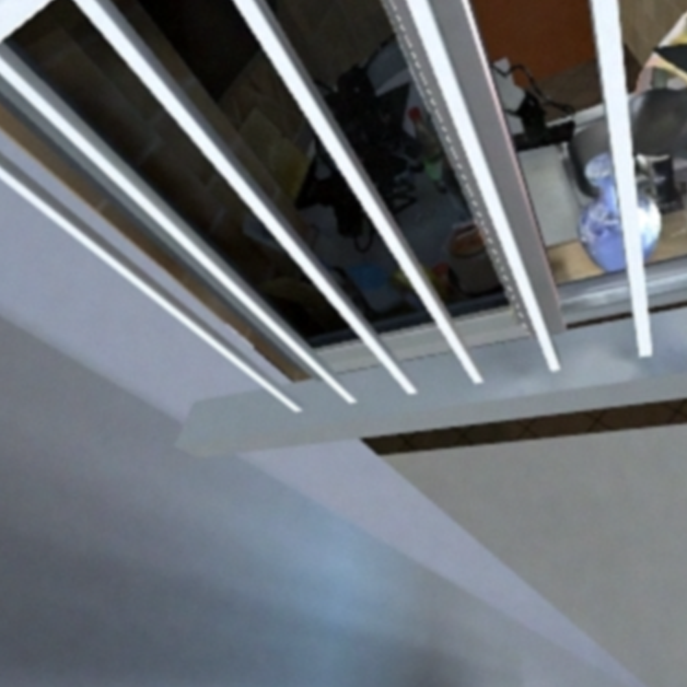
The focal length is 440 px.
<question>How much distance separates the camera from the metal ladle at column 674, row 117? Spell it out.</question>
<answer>Forty-three centimetres.</answer>
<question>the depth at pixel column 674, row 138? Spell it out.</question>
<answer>Forty-five centimetres.</answer>
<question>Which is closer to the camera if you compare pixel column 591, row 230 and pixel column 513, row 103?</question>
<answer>Pixel column 591, row 230.</answer>
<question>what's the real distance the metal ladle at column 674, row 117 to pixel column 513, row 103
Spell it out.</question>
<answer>Sixty-seven centimetres.</answer>
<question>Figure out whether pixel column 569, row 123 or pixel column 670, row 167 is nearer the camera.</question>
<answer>Pixel column 670, row 167.</answer>
